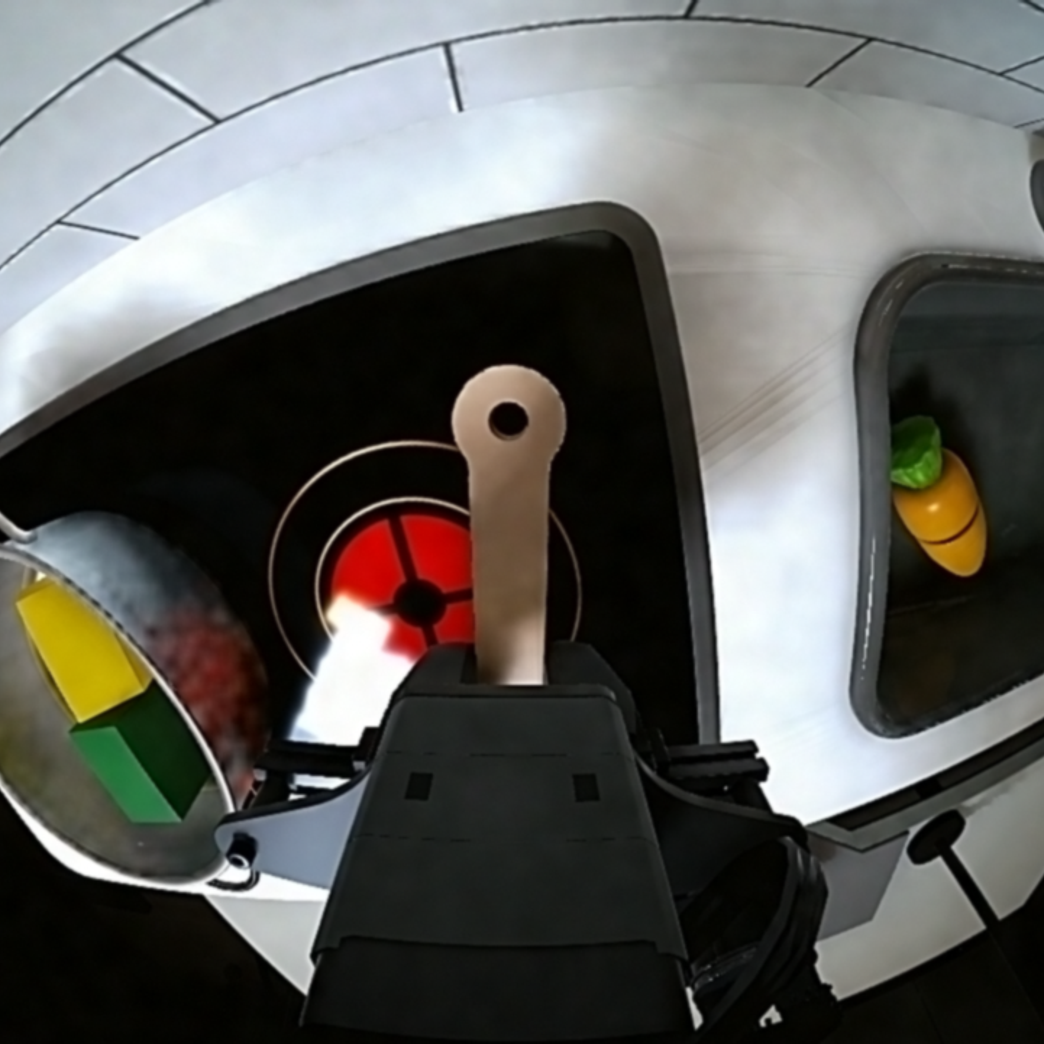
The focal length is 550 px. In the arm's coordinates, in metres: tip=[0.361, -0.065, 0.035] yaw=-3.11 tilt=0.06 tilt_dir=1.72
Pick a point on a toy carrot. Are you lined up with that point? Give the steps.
Toy carrot: at (920, 474)
Where the gripper would land: (511, 639)
Gap right in the picture ≈ 0.155 m
Gap up in the picture ≈ 0.046 m
Picture right, in the arm's axes = (cos(yaw), sin(yaw)) = (cos(-3.11), sin(-3.11)) = (-1.000, -0.032)
Picture up, in the arm's axes = (-sin(yaw), cos(yaw)) = (0.032, -1.000)
Move = gap right × picture right + gap up × picture up = 0.155 × (-1.000, -0.032) + 0.046 × (0.032, -1.000) = (-0.154, -0.051) m
Target = tip + move = (0.361, -0.065) + (-0.154, -0.051) = (0.207, -0.116) m
Length of the move = √((-0.154)² + (-0.051)²) = 0.162 m
Lined up (within 0.02 m)? 0.162 ≥ 0.02, so no
